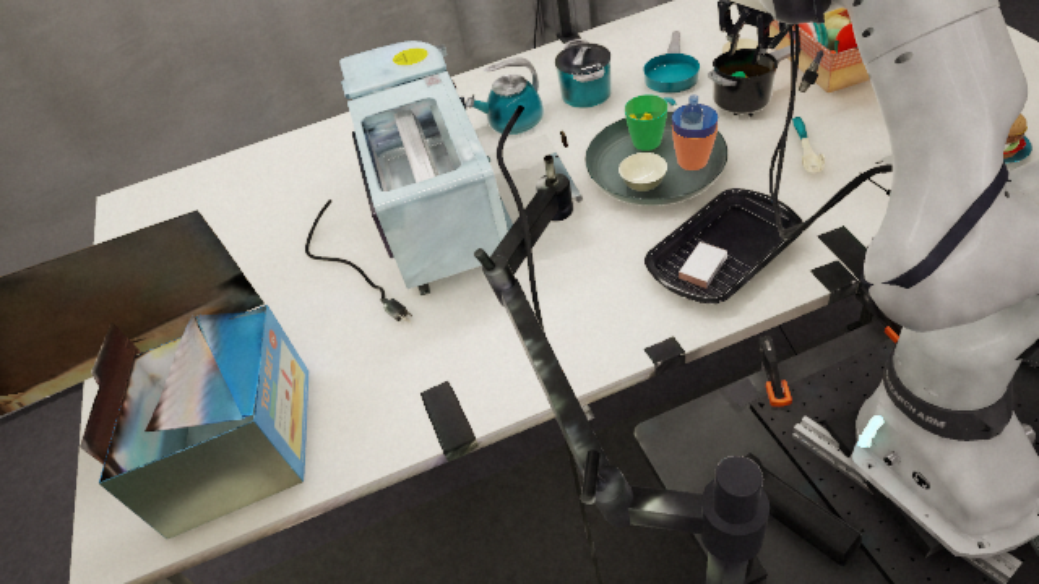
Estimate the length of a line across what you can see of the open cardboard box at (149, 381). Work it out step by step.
True size ≈ 38.8 cm
Endpoints: (92, 245), (209, 522)
Size in the image = √((209 - 92)² + (522 - 245)²) = 301 px
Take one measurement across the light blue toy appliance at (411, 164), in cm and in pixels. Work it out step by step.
True size ≈ 19.1 cm
Endpoints: (363, 184), (478, 138)
Size in the image = √((478 - 363)² + (184 - 138)²) = 124 px
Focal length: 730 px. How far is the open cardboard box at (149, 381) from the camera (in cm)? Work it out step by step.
Depth = focal length × true size / size in the image = 730 × 38.8 / 301 = 94.1 cm
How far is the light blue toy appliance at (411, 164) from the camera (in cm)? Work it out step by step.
Depth = focal length × true size / size in the image = 730 × 19.1 / 124 = 112.4 cm
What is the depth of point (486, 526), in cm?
175.0
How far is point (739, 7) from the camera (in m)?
1.272
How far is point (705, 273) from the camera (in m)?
1.116
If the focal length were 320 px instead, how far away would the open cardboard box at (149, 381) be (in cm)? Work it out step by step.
Depth = focal length × true size / size in the image = 320 × 38.8 / 301 = 41.2 cm
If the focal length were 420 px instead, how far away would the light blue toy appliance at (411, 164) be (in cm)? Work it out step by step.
Depth = focal length × true size / size in the image = 420 × 19.1 / 124 = 64.7 cm
